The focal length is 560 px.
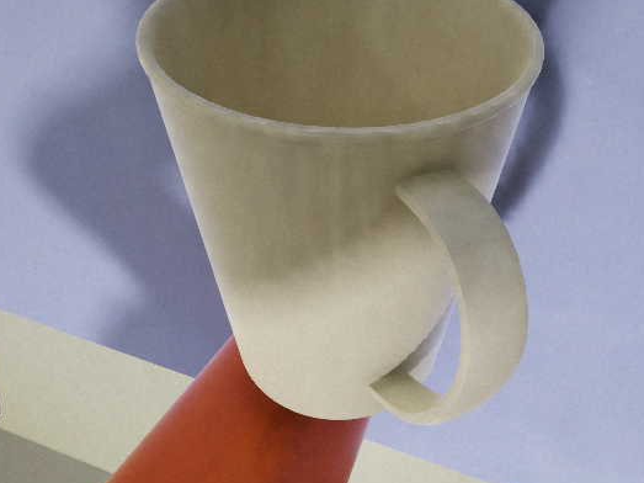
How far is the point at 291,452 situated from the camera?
18.6cm

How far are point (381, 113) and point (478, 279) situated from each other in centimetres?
9.7

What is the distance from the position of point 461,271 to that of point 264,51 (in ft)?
0.320

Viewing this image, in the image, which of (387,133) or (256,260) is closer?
(387,133)

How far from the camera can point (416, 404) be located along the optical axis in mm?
128

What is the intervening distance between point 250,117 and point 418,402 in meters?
0.076

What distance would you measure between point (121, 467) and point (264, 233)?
0.400 feet

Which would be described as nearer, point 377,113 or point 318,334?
point 318,334

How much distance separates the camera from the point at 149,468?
17.8 centimetres

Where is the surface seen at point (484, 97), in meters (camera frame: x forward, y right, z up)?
(0.141, 0.041, 0.036)

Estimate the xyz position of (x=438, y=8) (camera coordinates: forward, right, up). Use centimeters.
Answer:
(14.5, 3.0, 5.9)

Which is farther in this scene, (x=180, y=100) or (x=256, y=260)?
(x=256, y=260)

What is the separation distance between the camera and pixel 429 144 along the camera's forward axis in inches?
3.72

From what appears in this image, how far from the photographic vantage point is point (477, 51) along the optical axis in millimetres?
141

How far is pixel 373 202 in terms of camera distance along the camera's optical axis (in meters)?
0.102

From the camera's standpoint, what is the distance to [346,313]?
12.7cm

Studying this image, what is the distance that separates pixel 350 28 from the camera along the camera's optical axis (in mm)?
159
